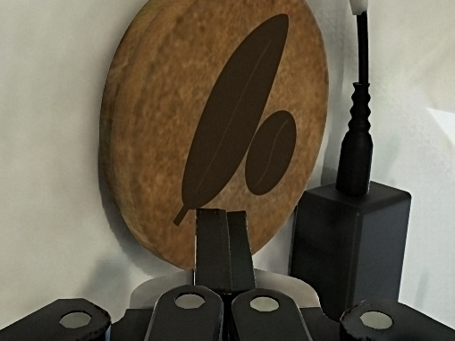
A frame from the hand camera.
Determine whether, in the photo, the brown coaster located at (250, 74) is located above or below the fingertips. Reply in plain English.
In the photo, the brown coaster located at (250, 74) is above the fingertips.
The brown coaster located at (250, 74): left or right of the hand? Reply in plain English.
Right for the brown coaster located at (250, 74).
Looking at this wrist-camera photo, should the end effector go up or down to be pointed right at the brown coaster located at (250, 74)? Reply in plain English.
Up, toward the brown coaster located at (250, 74).
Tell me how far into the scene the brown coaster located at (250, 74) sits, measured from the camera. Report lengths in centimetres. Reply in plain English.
Roughly 24.2 cm.
